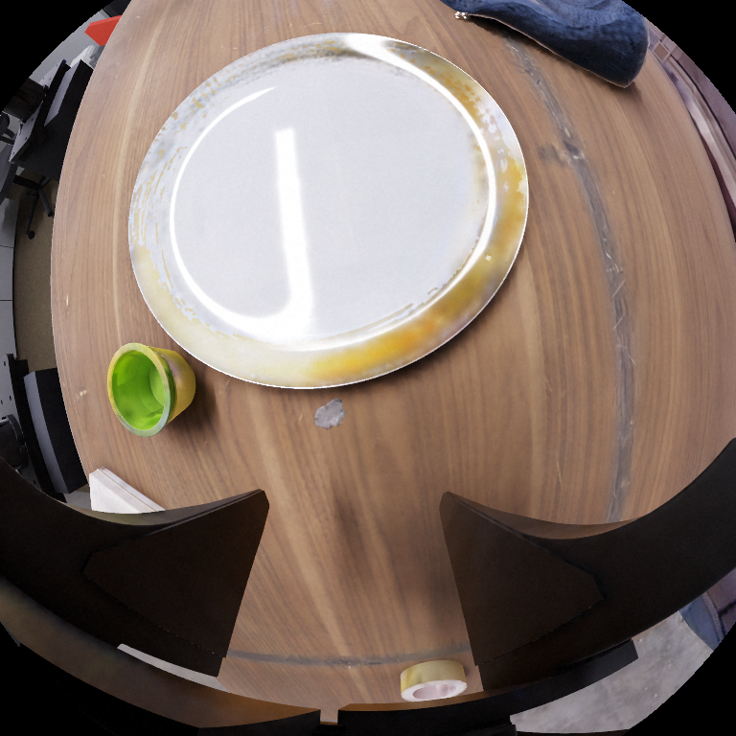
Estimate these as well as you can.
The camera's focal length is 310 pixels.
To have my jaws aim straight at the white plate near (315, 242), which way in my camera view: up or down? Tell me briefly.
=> Up from the camera's view.
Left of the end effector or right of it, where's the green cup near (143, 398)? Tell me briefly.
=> Should be left.
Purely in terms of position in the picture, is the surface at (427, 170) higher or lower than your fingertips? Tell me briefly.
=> In the picture, the surface at (427, 170) appears higher than the fingertips.
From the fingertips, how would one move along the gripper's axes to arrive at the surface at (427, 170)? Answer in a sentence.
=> 4.3 centimetres right, 13.3 centimetres up and 12.2 centimetres forward to get there.
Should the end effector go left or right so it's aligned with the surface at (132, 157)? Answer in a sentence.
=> I'd say left.
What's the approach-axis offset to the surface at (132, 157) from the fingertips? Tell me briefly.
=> Approximately 15.2 centimetres.
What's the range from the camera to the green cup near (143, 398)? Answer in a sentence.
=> The green cup near (143, 398) sits about 16.9 centimetres away.
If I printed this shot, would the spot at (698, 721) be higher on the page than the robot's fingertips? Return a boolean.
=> False.
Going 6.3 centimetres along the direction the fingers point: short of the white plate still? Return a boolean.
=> True
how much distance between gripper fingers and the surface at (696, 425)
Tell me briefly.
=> Approximately 33.1 centimetres.
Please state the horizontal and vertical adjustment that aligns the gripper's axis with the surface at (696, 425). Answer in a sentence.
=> The sideways and vertical offset from the gripper's axis to the surface at (696, 425) is 32.6 centimetres right and 2.8 centimetres down.
